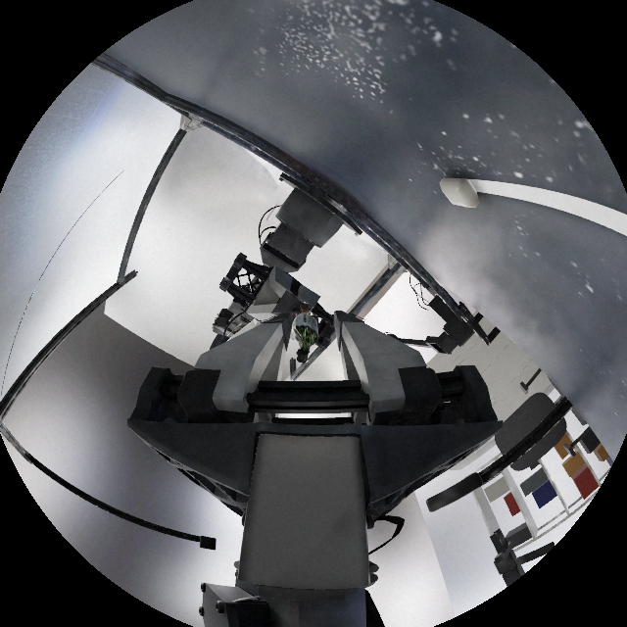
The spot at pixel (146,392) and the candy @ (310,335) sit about 10.9cm from each other.
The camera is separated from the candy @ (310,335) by 15.8cm.
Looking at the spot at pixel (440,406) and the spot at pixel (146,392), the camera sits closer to the spot at pixel (146,392).
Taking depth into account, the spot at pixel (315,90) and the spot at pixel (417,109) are 7.0cm apart.
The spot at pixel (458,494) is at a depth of 21.3cm.
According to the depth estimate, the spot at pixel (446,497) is 22.3cm from the camera.
